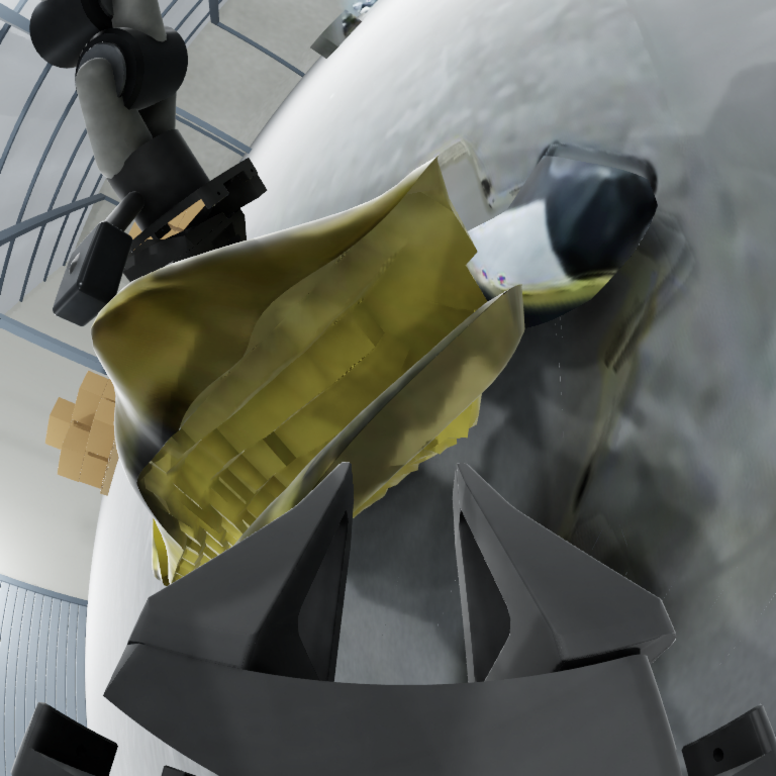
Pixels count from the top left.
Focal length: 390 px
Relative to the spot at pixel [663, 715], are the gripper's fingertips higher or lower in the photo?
The gripper's fingertips are higher in the photo.
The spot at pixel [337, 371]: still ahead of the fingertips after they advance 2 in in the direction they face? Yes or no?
yes
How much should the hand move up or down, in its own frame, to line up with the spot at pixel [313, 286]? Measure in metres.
You'd move 0.045 m up.
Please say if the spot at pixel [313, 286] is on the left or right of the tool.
From what I can see, left.
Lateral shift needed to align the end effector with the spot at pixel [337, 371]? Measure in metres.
About 0.029 m left.
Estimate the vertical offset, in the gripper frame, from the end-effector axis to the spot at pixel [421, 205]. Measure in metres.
The gripper should go 0.075 m up.
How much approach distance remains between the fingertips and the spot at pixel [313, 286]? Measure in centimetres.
I'd say 5.4 cm.
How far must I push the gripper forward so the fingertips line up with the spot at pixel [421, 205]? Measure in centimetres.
About 6.2 cm along the axis.
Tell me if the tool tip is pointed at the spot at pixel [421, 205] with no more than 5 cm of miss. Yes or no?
no
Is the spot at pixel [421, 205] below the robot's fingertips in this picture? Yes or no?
No.
